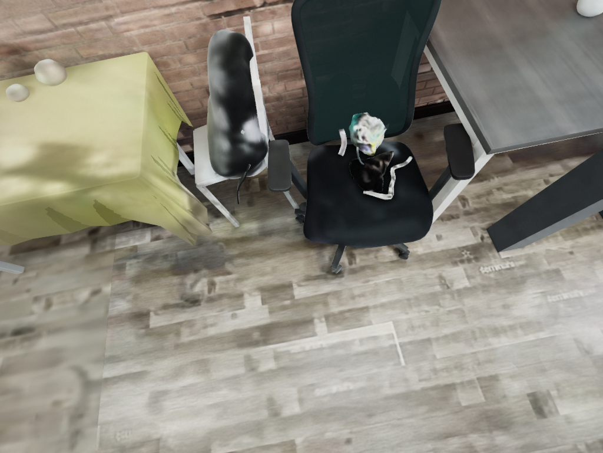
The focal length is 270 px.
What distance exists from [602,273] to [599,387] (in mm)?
553

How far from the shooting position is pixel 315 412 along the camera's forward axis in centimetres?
126.4

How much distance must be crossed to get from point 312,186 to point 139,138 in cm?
68.5

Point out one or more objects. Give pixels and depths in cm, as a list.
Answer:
- black bag (230, 128): 101.9 cm

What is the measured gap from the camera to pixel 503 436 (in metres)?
1.175

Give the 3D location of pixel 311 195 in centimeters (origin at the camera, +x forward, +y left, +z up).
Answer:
(120.2, -4.3, 13.6)

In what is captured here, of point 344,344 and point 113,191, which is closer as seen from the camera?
point 113,191

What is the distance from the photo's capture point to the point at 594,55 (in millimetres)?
956

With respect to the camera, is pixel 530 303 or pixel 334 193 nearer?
pixel 334 193

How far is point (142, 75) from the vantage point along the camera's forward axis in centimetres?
109.2

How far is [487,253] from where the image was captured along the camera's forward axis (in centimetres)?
148.1

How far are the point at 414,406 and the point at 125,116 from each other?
170.7 centimetres

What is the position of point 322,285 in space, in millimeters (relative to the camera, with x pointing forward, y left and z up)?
(1485, -117, -322)

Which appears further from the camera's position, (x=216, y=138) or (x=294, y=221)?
(x=294, y=221)

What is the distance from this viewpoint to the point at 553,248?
4.799 ft

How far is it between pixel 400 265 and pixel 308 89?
1.000 meters

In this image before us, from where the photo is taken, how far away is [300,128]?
1764mm

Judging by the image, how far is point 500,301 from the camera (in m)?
1.383
